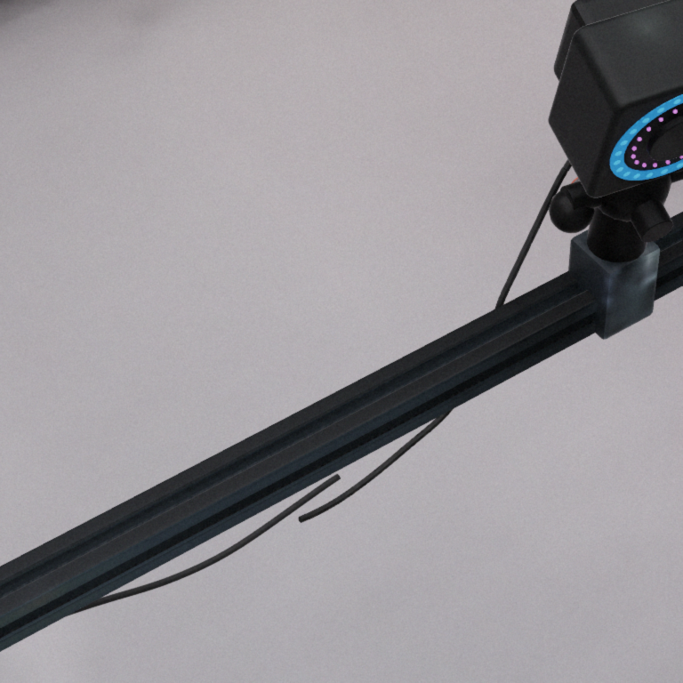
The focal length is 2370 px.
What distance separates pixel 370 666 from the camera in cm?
287.2

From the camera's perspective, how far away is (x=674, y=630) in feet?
9.517

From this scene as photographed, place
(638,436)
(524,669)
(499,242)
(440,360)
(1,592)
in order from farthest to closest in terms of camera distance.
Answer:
(499,242), (638,436), (524,669), (440,360), (1,592)

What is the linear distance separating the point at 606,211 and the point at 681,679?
1.147m

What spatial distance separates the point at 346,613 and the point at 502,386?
42.9cm

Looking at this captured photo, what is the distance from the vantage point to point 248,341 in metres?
3.242

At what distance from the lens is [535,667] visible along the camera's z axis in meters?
2.867

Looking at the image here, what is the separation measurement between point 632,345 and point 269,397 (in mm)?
500

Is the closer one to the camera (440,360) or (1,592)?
(1,592)

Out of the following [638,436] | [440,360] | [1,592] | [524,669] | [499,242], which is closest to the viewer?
[1,592]

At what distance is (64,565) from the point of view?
1.724 meters

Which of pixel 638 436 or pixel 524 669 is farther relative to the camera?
pixel 638 436

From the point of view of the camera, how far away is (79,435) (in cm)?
313.2

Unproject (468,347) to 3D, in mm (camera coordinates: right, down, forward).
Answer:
(101, 5, 1883)

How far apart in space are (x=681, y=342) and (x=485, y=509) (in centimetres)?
40.1

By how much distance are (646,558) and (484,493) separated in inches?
8.91

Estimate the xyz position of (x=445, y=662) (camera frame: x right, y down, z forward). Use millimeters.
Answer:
(126, 389, 2875)

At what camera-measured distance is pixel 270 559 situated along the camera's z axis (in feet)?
9.796

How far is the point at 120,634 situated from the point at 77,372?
0.445 m

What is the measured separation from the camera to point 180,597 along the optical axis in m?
2.948

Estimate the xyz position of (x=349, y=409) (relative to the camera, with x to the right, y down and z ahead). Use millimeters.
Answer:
(7, 53, 1839)

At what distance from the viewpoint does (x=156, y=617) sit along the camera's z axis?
2927mm

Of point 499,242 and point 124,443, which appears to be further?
point 499,242
